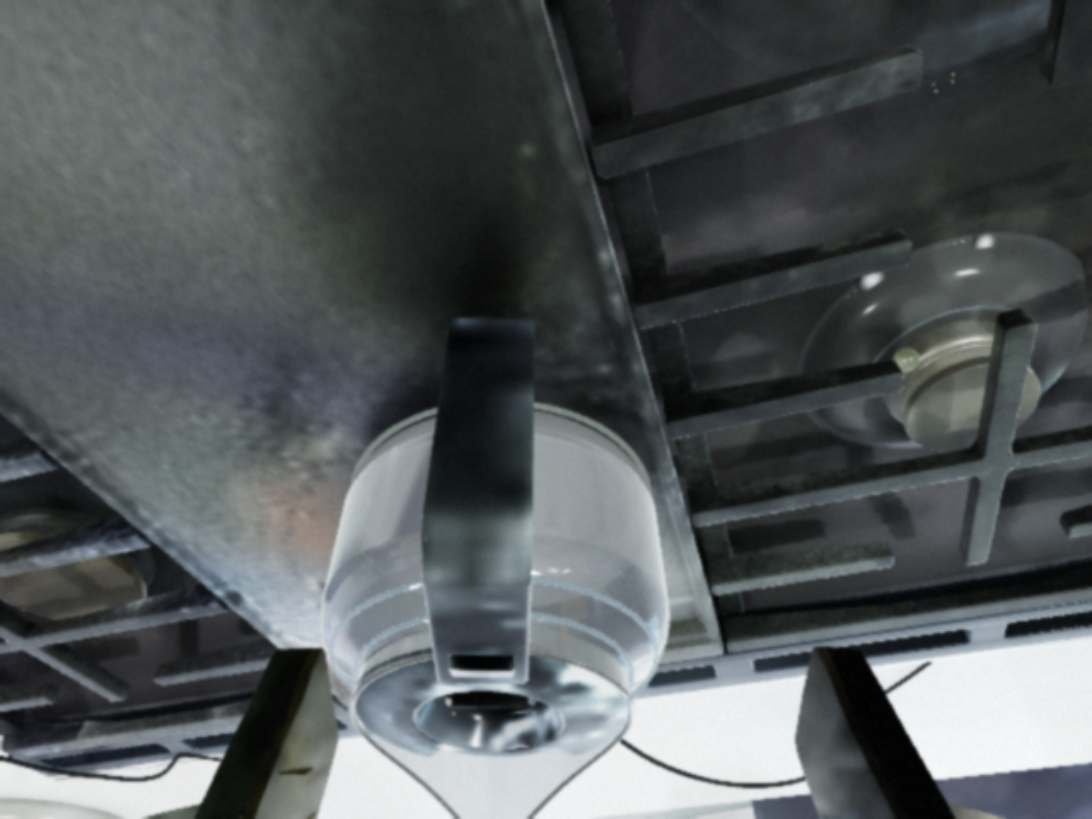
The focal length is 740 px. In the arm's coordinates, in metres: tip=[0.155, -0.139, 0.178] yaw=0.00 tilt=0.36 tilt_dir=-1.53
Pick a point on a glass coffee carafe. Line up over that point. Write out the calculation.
Glass coffee carafe: pixel (548, 620)
Going straight down, the gripper lands at: (551, 213)
Offset right in the image ≈ -0.002 m
Offset up in the image ≈ -0.089 m
Image right, in the arm's axes = (cos(yaw), sin(yaw)) = (cos(0.00), sin(0.00)) = (1.000, 0.000)
Image up, in the arm's axes = (-sin(yaw), cos(yaw)) = (0.000, 1.000)
Move = offset right × image right + offset up × image up = -0.002 × (1.000, 0.000) + (-0.089) × (0.000, 1.000) = (-0.002, -0.089) m
Target = tip + move = (0.155, -0.139) + (-0.002, -0.089) = (0.153, -0.228) m
Length of the move = √((-0.002)² + (-0.089)²) = 0.089 m
Lined up before moving (within 0.02 m)? 0.089 ≥ 0.02, so no
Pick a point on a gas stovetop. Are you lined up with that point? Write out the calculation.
Gas stovetop: pixel (592, 43)
Going straight down, the gripper lands at: (551, 213)
Offset right in the image ≈ 0.011 m
Offset up in the image ≈ 0.043 m
Image right, in the arm's axes = (cos(yaw), sin(yaw)) = (cos(0.00), sin(0.00)) = (1.000, 0.000)
Image up, in the arm's axes = (-sin(yaw), cos(yaw)) = (0.000, 1.000)
Move = offset right × image right + offset up × image up = 0.011 × (1.000, 0.000) + 0.043 × (0.000, 1.000) = (0.011, 0.043) m
Target = tip + move = (0.155, -0.139) + (0.011, 0.043) = (0.166, -0.096) m
Length of the move = √(0.011² + 0.043²) = 0.044 m
Lined up (within 0.02 m)? 0.044 ≥ 0.02, so no
